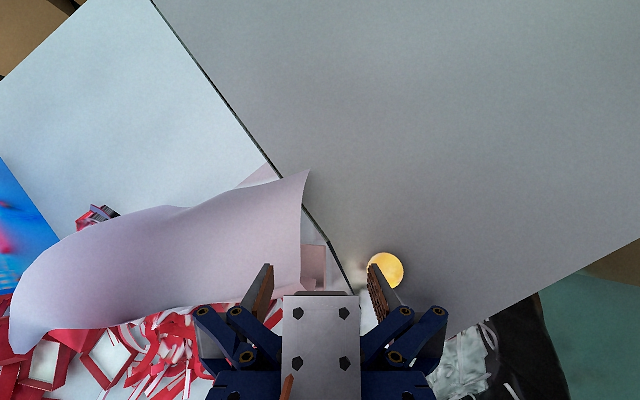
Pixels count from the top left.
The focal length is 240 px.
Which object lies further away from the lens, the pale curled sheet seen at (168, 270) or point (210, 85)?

Point (210, 85) is deeper.

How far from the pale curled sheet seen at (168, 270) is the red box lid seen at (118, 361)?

Approximately 0.316 m.

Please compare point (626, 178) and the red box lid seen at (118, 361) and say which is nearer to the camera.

That would be point (626, 178).

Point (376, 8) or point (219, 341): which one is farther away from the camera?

It's point (376, 8).

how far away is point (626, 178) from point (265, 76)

It comes to 0.646 m.

